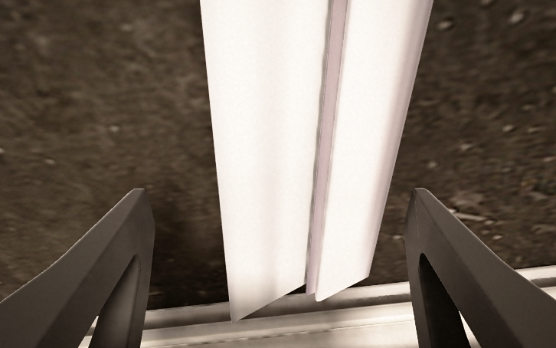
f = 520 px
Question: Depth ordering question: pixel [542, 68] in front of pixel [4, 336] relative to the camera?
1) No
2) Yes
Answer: 1

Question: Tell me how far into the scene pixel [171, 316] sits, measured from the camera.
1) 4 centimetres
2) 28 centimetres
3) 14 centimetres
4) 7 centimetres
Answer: 2

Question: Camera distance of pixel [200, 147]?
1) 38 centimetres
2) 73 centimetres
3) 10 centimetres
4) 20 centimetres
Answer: 4

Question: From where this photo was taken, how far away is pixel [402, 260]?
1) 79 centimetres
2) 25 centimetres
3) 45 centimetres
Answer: 2

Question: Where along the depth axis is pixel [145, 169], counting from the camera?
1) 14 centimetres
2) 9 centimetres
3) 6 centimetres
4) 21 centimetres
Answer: 4

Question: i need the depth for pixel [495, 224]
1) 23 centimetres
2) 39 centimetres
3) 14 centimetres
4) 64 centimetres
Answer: 1

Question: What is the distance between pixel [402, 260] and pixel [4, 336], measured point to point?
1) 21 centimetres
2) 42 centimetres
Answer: 1

